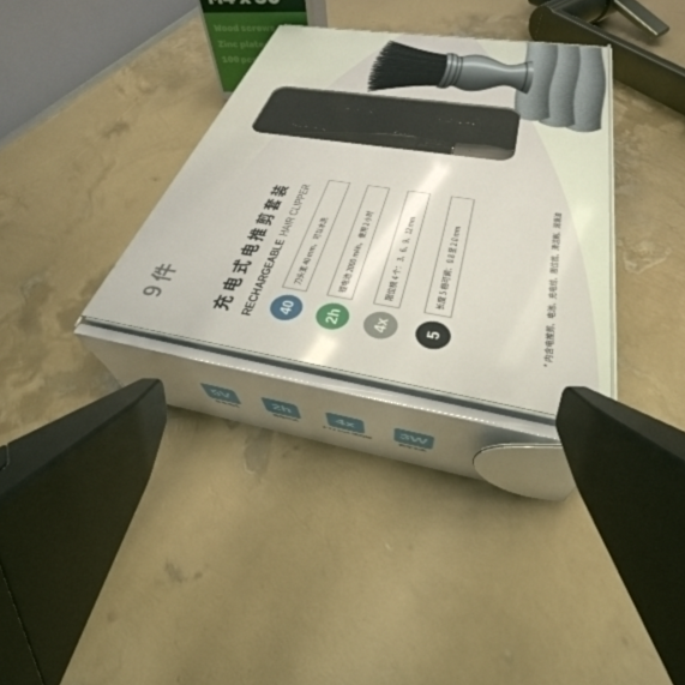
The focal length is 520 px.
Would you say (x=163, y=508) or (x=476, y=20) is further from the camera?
(x=476, y=20)

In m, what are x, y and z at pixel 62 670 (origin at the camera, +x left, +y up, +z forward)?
(0.043, -0.050, 0.078)

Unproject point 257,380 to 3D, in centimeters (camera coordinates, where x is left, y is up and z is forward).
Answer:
(3.4, -1.5, 20.7)

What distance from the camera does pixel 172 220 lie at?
9.94 inches

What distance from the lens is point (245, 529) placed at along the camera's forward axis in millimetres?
227

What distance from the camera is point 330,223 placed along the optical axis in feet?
0.81

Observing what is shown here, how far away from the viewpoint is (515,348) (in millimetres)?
201

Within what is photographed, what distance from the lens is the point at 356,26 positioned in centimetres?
48.3

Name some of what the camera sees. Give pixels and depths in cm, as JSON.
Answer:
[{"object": "white box", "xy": [258, 289], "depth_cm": 22.4}]

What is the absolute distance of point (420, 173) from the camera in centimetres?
26.3

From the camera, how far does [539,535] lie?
22.1 centimetres

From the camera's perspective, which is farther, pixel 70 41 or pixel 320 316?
pixel 70 41

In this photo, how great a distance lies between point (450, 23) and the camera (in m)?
0.48

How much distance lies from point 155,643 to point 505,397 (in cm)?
16.7

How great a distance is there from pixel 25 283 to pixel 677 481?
0.35 meters

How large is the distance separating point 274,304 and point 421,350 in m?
0.07

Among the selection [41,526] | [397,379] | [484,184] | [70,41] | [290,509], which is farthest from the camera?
[70,41]

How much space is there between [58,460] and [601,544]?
8.57 inches
